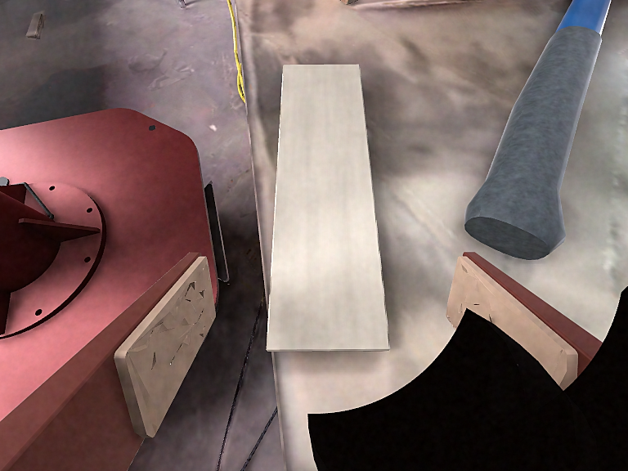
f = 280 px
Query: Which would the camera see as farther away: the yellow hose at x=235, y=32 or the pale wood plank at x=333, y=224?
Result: The yellow hose
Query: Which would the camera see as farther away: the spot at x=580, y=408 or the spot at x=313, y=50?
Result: The spot at x=313, y=50
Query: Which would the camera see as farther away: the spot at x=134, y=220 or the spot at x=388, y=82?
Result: The spot at x=134, y=220
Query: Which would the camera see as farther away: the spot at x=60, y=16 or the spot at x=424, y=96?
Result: The spot at x=60, y=16
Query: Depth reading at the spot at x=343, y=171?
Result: ~13.1 cm
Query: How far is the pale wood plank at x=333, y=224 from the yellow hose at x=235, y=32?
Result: ~98.7 cm
